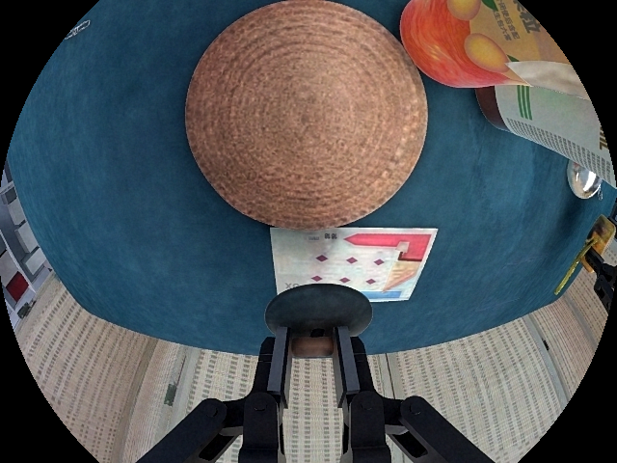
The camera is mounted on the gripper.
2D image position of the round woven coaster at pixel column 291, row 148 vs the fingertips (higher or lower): higher
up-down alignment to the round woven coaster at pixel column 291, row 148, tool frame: 9 cm up
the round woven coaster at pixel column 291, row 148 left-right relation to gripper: left
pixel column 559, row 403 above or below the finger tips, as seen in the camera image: below
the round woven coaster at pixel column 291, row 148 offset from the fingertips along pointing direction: 7 cm
